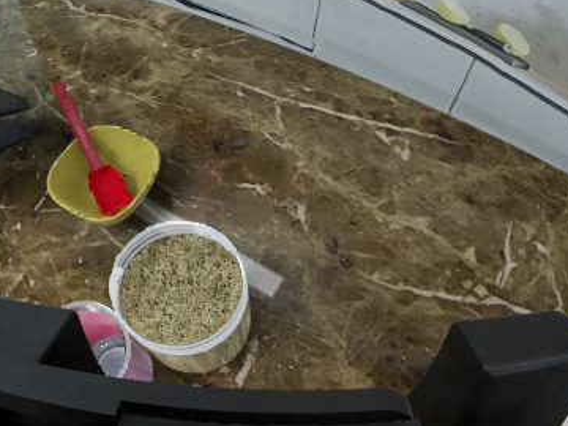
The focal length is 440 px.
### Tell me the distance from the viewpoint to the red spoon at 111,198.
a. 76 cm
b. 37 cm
b

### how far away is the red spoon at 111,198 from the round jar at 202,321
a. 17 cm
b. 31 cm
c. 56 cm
a

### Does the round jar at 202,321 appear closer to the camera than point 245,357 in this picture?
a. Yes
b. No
a

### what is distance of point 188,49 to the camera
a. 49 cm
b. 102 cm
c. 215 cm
a

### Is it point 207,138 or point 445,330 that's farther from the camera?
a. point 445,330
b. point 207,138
b

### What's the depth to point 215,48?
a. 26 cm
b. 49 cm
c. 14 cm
b

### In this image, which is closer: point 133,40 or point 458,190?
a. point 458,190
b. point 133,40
a

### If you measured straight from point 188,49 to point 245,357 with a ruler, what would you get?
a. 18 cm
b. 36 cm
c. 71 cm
b

